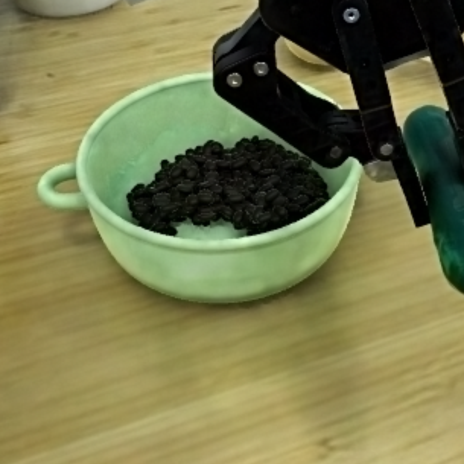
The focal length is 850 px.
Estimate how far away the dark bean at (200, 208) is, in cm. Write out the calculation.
Actual span ≈ 2.2 cm
Endpoints: (186, 217), (220, 198)
Apparent span = √((220 − 186)² + (217 − 198)²) = 39 px
Distance from the camera = focal length × actual span ÷ apparent span = 850 × 2.2 ÷ 39 = 47.9 cm
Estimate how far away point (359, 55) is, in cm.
28.7
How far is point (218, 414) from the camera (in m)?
0.40
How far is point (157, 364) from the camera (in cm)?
42.2
